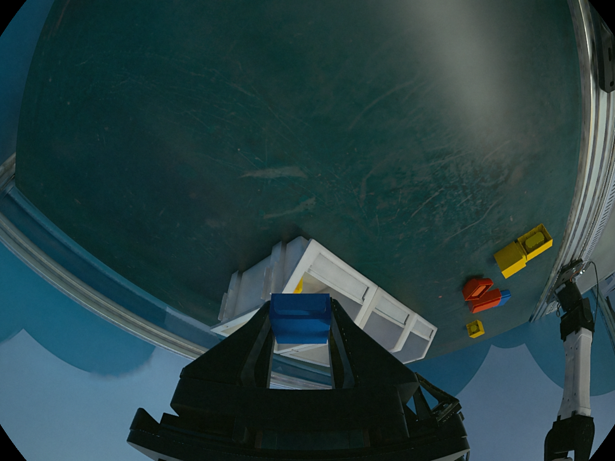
Question: checking depth order, the yellow toy brick at pixel (535,237) or point (427,300) nearer the camera?
Answer: The yellow toy brick at pixel (535,237)

Question: Point (241,350) vs the white container at pixel (406,354): is the first one farther from the camera?
Answer: Nope

Question: From where this photo was taken, how far away is point (440,262)?
Answer: 30.8 cm

Question: In terms of depth, which comes first from the camera: point (389,99) or point (255,159)?
Answer: Point (389,99)

